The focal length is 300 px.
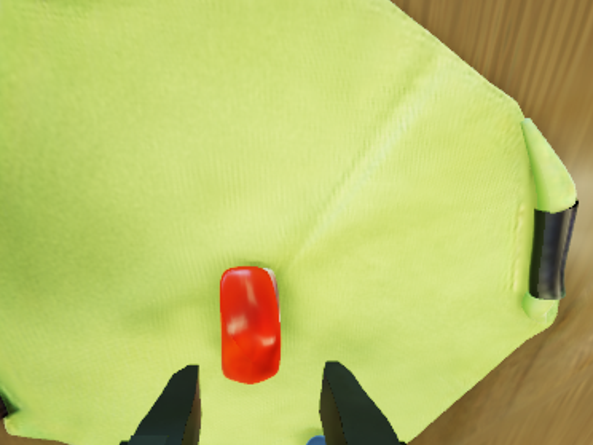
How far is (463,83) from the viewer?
0.451ft

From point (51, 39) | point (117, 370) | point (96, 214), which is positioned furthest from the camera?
point (117, 370)

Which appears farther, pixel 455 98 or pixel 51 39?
pixel 455 98

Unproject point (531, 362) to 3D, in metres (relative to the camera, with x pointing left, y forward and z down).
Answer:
(-0.137, 0.201, 0.089)

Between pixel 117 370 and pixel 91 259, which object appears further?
pixel 117 370

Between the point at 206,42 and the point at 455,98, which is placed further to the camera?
the point at 455,98

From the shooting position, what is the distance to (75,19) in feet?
0.347

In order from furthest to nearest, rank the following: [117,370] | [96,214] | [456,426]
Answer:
[456,426] > [117,370] > [96,214]

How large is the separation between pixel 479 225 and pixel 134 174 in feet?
0.524

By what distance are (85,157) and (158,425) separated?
108mm

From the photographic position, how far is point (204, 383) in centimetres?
16.5

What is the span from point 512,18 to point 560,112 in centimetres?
4.4

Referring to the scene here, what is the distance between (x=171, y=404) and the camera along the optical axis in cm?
9.7

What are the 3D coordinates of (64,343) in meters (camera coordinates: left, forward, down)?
(0.128, 0.140, 0.067)

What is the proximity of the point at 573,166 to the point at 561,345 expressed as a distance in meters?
0.109

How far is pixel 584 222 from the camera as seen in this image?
0.565ft

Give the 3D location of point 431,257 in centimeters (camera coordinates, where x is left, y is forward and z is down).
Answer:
(-6.2, 16.2, 2.0)

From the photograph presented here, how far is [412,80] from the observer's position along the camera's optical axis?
0.441 ft

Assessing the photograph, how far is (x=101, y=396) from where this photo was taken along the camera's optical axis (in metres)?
0.156

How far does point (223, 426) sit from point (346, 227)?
0.500ft

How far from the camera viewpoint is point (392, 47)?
129 millimetres

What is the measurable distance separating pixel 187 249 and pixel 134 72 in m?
0.074

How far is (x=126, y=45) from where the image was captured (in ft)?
0.365
